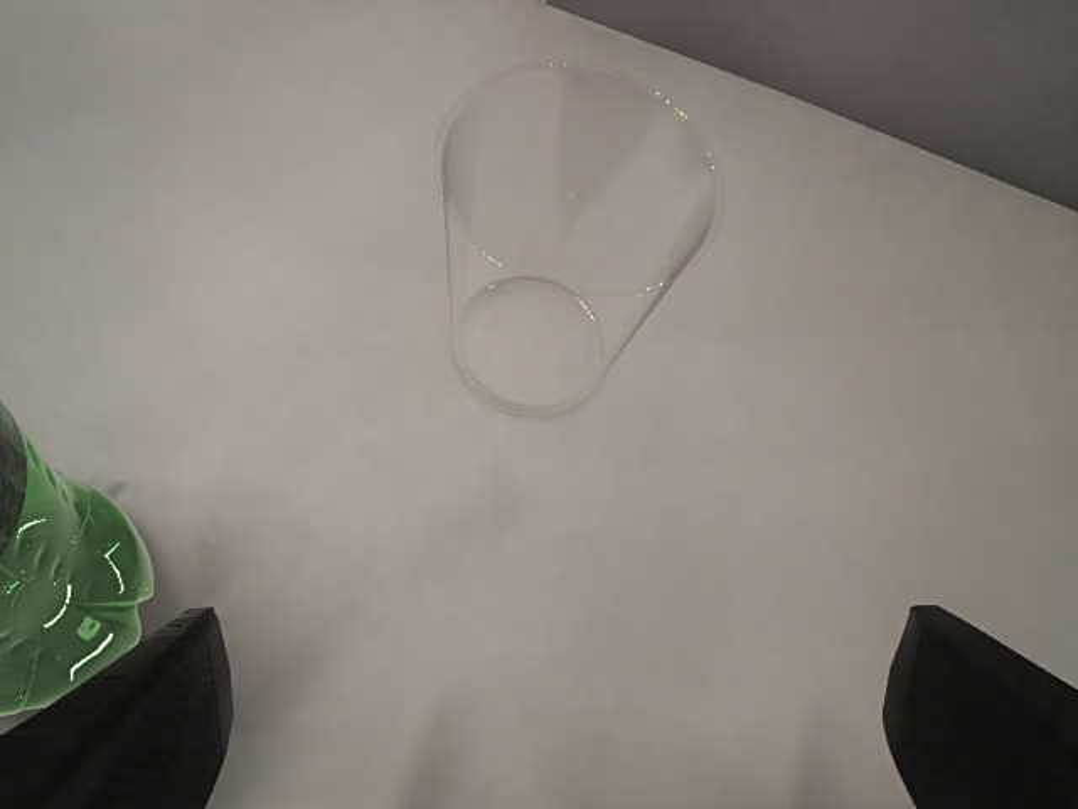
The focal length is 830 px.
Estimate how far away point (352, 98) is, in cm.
32.8
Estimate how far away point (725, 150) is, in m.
0.347
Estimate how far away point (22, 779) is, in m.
0.077
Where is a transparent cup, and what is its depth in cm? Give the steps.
Location: (553, 174)
Edges: (567, 59), (600, 380)
Size in the image = sqrt((600 - 567)^2 + (380 - 59)^2) = 323 px
Real size: about 9.3 cm
Distance = focal length * real size / size in the image = 830 * 9.3 / 323 = 23.9 cm
